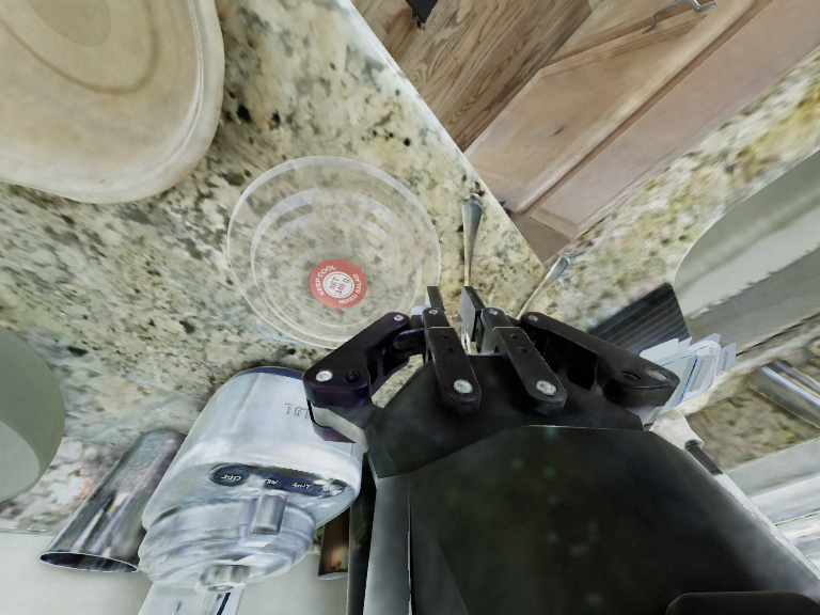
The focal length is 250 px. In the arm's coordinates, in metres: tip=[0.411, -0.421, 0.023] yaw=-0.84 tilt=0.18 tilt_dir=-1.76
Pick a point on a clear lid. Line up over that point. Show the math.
Clear lid: at (325, 265)
Going straight down, the gripper lands at: (424, 247)
Error right in the picture: about -0.095 m
Error up in the picture: about -0.001 m
Picture right, in the arm's axes = (cos(yaw), sin(yaw)) = (cos(-0.84), sin(-0.84)) = (0.667, -0.745)
Picture up, in the arm's axes = (-sin(yaw), cos(yaw)) = (0.745, 0.667)
Move = error right * picture right + error up * picture up = -0.095 * (0.667, -0.745) + (-0.001) * (0.745, 0.667) = (-0.064, 0.070) m
New position = tip + move = (0.411, -0.421) + (-0.064, 0.070) = (0.347, -0.351) m
Length of the move = sqrt((-0.064)^2 + 0.070^2) = 0.095 m
Lined up before the move (within 0.02 m)? 0.095 >= 0.02, so no
